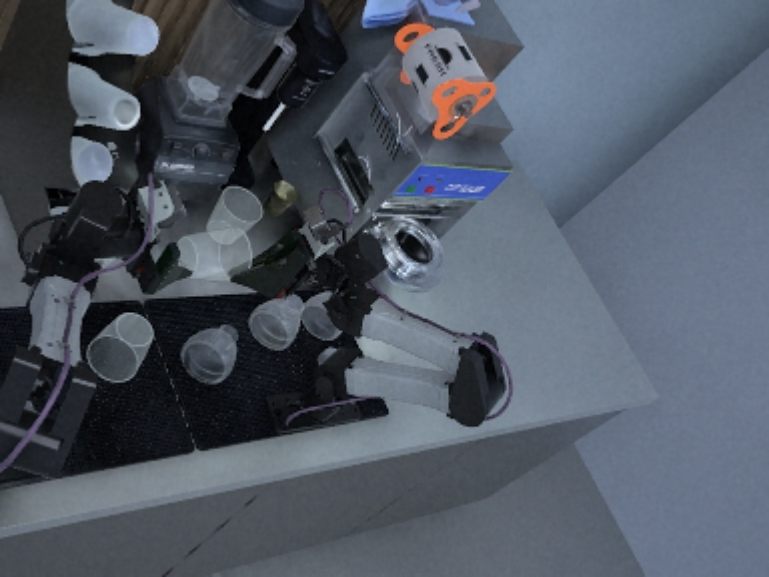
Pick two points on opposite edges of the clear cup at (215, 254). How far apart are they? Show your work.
Actual size: about 8.1 cm
Opposite edges: (212, 230), (219, 282)
Size in the image = sqrt((219 - 212)^2 + (282 - 230)^2) = 52 px
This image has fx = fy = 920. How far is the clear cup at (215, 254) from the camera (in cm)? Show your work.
Depth = focal length * actual size / size in the image = 920 * 8.1 / 52 = 143.3 cm
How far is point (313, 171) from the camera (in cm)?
192.7
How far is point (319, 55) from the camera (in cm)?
168.1
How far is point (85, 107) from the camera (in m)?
1.41
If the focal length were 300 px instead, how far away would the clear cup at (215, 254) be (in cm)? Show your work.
Depth = focal length * actual size / size in the image = 300 * 8.1 / 52 = 46.7 cm
